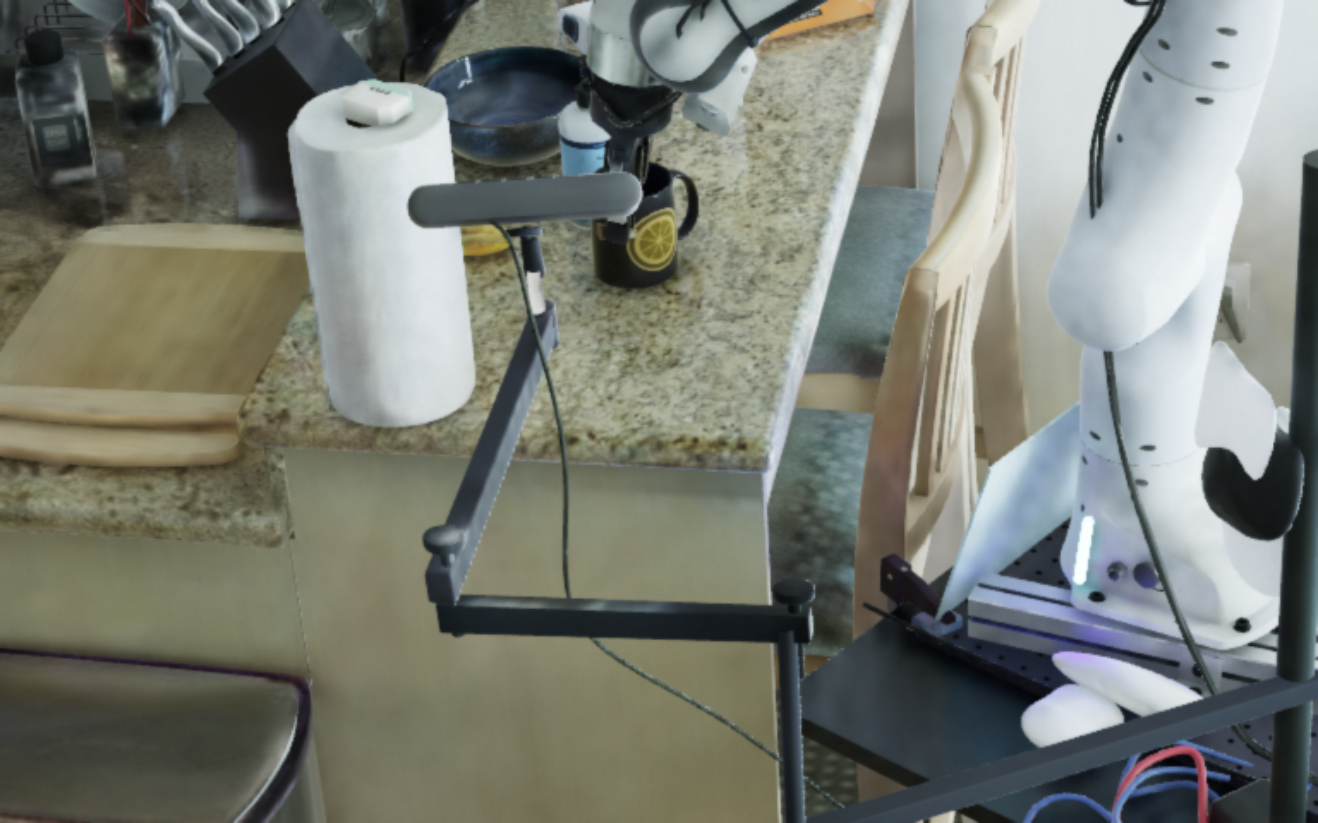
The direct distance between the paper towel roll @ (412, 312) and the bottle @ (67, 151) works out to 0.9 m.
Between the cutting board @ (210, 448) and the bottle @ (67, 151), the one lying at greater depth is the bottle.
